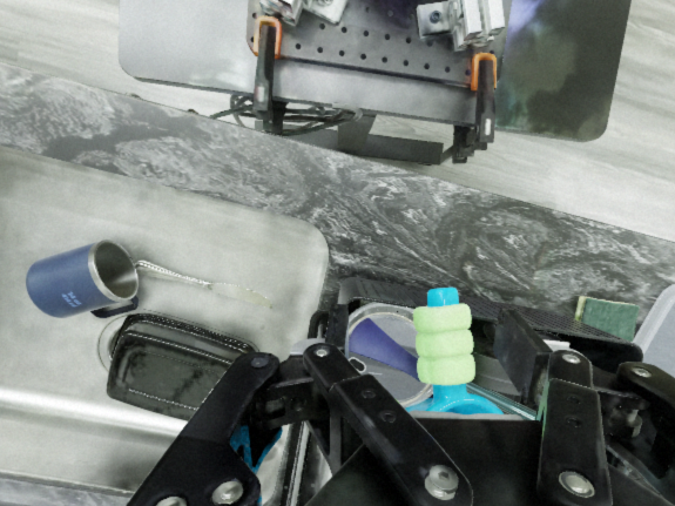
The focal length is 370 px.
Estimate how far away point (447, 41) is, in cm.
44.2
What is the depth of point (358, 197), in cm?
43.8
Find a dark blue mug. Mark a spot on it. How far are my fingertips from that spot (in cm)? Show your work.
Where the fingertips would meet: at (421, 322), depth ≈ 17.1 cm
Dark blue mug: at (80, 285), depth ≈ 48.6 cm
Forward = object depth - fingertip depth = 48.6 - 17.1 = 31.5 cm
Right of the fingertips ≈ -39.2 cm
Down from the fingertips ≈ -0.5 cm
Straight-line distance = sqrt(forward^2 + right^2 + down^2) = sqrt(31.5^2 + (-39.2)^2 + (-0.5)^2) = 50.3 cm
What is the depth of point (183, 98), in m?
1.207
